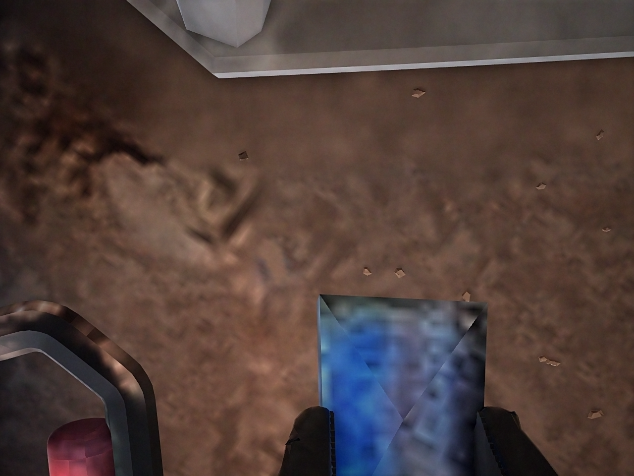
Prompt: I need the actual distance from pixel [329, 309] to pixel [64, 366], not the on-screen one. In millimetres, please. Format: JSON
Response: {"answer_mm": 62}

Prompt: I want to know how far pixel [419, 431] is from the camera. In millimetres, please. Format: JSON
Response: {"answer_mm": 99}

Prompt: farther from camera: pixel [492, 37] or pixel [95, 422]? Format: JSON
Response: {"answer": "pixel [492, 37]"}

Prompt: Say whether pixel [332, 61] is located less than 390mm from the camera that shot this. Format: JSON
Response: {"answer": true}

Prompt: What depth would a depth sensor at the camera report for pixel [64, 366], in millimetres? Format: JSON
Response: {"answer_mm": 134}

Prompt: Please determine whether pixel [72, 372] is closer to the camera than pixel [329, 309]. Format: JSON
Response: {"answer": false}

Prompt: Give the 3D distance separating pixel [419, 431] and pixel [95, 422]. In millimetres, please. Format: JSON
Response: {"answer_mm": 73}

